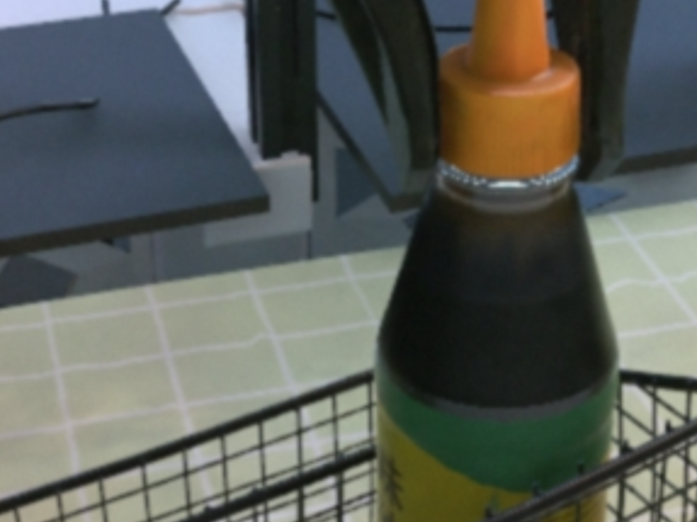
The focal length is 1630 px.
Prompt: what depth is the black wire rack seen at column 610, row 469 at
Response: approx. 34.8cm

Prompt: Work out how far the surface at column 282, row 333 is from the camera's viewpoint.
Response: approx. 73.4cm

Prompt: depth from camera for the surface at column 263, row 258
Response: approx. 94.3cm

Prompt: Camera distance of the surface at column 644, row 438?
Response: approx. 66.9cm

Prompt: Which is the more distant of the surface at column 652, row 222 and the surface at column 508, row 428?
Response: the surface at column 652, row 222

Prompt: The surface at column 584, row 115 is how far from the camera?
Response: approx. 33.9cm

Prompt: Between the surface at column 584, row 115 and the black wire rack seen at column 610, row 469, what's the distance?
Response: approx. 7.6cm

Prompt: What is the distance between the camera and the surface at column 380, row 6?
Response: approx. 32.8cm

